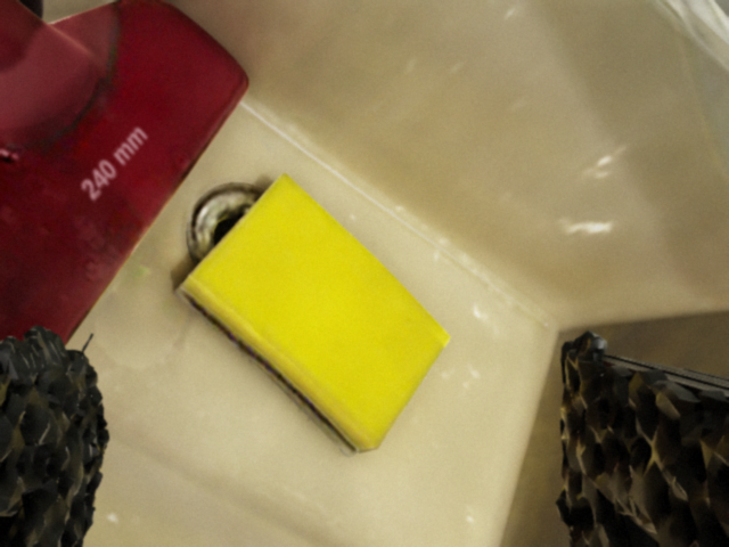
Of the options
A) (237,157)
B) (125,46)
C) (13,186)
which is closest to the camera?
(13,186)

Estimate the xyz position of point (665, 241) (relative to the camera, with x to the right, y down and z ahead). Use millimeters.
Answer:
(141, -15, 402)

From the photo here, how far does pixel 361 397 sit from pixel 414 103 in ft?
0.453

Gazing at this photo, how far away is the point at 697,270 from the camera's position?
0.410 meters

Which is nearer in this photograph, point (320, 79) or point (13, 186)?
point (13, 186)

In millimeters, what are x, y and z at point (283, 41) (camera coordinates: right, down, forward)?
(-37, -106, 393)

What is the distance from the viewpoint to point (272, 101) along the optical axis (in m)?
0.435

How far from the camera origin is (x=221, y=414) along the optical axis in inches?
15.60

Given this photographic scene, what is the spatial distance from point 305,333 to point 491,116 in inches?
5.07

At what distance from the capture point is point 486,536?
446mm

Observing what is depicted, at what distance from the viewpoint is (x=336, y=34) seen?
37.5 cm

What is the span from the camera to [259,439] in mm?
402

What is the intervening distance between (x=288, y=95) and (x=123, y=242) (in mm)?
135

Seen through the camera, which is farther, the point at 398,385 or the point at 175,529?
the point at 398,385

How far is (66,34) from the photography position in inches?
13.85

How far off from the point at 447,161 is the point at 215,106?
0.113 metres

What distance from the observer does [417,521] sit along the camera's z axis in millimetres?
430
